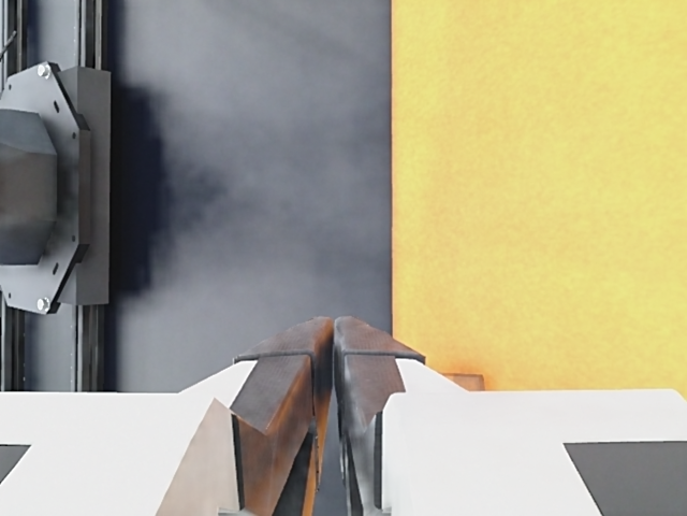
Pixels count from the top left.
Of the two, the point at <686, 284> and the point at <366, 314>, the farther is the point at <366, 314>.
The segment joining the point at <539, 319> and the point at <686, 284> has a length of 0.062 meters.
Seen from the camera, the point at <538, 38> lies at a depth of 0.295 meters.
